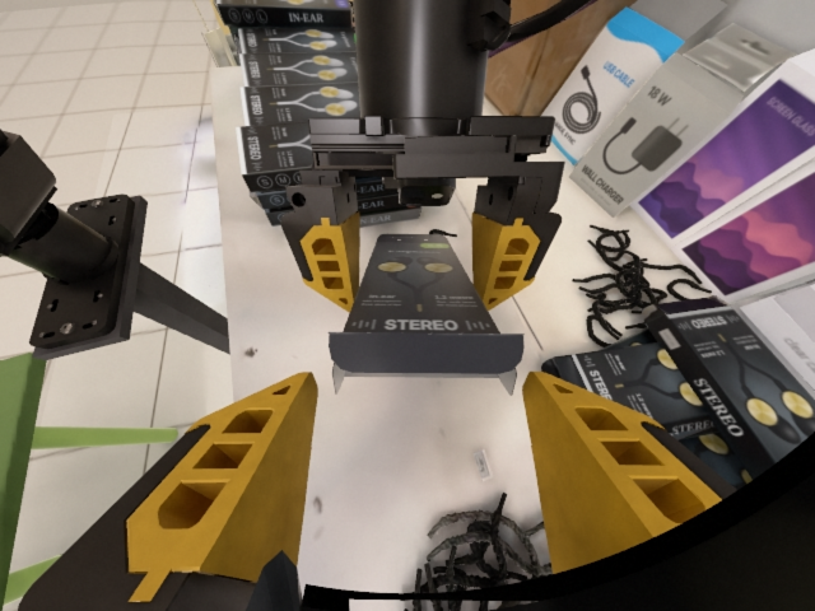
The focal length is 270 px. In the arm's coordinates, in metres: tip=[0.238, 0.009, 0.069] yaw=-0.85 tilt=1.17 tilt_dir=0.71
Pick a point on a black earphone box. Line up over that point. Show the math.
Black earphone box: pixel (425, 289)
Where the gripper would land: (409, 407)
Gap right in the image ≈ 0.006 m
Gap up in the image ≈ 0.057 m
Image right, in the arm's axes = (cos(yaw), sin(yaw)) = (cos(-0.85), sin(-0.85)) = (0.660, -0.751)
Image up, in the arm's axes = (-sin(yaw), cos(yaw)) = (0.751, 0.660)
Move = gap right × image right + gap up × image up = 0.006 × (0.660, -0.751) + 0.057 × (0.751, 0.660) = (0.047, 0.033) m
Target = tip + move = (0.238, 0.009) + (0.047, 0.033) = (0.285, 0.042) m
Length of the move = √(0.047² + 0.033²) = 0.057 m
Lined up already (within 0.02 m)? 0.057 ≥ 0.02, so no
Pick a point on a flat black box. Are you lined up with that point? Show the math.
Flat black box: pixel (702, 346)
Where the gripper would land: (409, 407)
Gap right in the image ≈ 0.278 m
Gap up in the image ≈ 0.053 m
Image right, in the arm's axes = (cos(yaw), sin(yaw)) = (cos(-0.85), sin(-0.85)) = (0.660, -0.751)
Image up, in the arm's axes = (-sin(yaw), cos(yaw)) = (0.751, 0.660)
Move = gap right × image right + gap up × image up = 0.278 × (0.660, -0.751) + 0.053 × (0.751, 0.660) = (0.223, -0.174) m
Target = tip + move = (0.238, 0.009) + (0.223, -0.174) = (0.461, -0.165) m
Length of the move = √(0.223² + (-0.174)²) = 0.283 m
Lined up (within 0.02 m)? 0.283 ≥ 0.02, so no
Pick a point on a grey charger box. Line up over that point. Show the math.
Grey charger box: pixel (664, 103)
Where the gripper would land: (409, 407)
Gap right in the image ≈ 0.286 m
Gap up in the image ≈ 0.317 m
Image right, in the arm's axes = (cos(yaw), sin(yaw)) = (cos(-0.85), sin(-0.85)) = (0.660, -0.751)
Image up, in the arm's axes = (-sin(yaw), cos(yaw)) = (0.751, 0.660)
Move = gap right × image right + gap up × image up = 0.286 × (0.660, -0.751) + 0.317 × (0.751, 0.660) = (0.427, -0.006) m
Target = tip + move = (0.238, 0.009) + (0.427, -0.006) = (0.665, 0.003) m
Length of the move = √(0.427² + (-0.006)²) = 0.427 m
Lined up already (within 0.02 m)? 0.427 ≥ 0.02, so no
